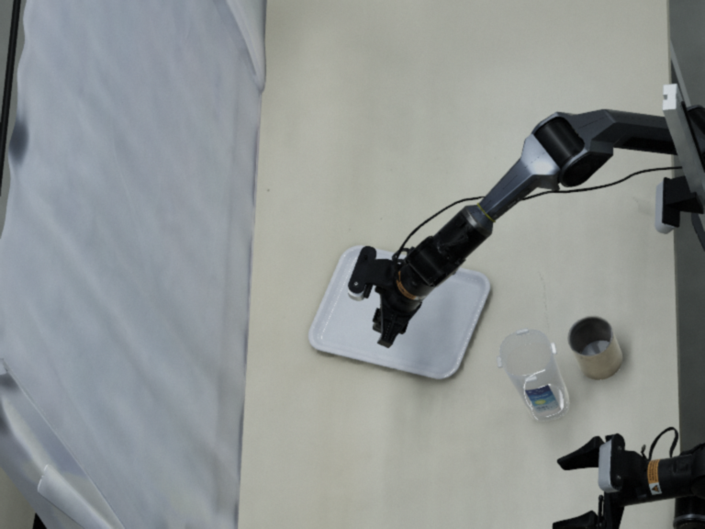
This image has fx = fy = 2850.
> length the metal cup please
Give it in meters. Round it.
about 0.1 meters
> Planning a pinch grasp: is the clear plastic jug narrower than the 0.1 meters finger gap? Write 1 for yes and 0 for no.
1
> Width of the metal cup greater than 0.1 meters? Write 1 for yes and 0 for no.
0
